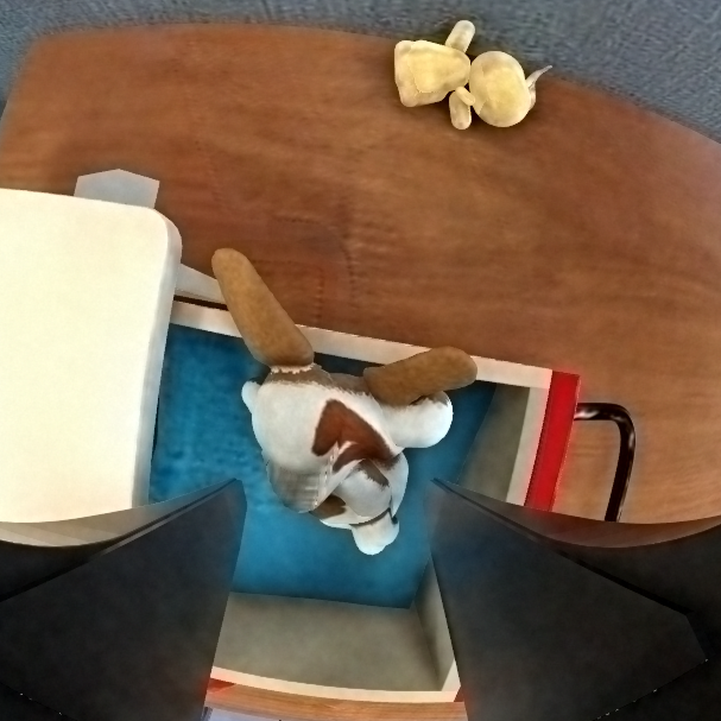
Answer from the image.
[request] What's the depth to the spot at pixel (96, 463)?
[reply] 8.8 centimetres
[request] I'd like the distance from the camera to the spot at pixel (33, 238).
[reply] 8.4 centimetres
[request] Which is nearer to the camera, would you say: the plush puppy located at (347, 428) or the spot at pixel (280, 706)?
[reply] the plush puppy located at (347, 428)
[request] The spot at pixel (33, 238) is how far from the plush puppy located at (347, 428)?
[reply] 8.8 centimetres
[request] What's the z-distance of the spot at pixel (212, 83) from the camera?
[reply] 18.0 centimetres
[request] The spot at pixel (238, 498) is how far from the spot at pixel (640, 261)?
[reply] 22.0 centimetres
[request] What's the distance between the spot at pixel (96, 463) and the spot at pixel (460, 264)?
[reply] 16.4 centimetres
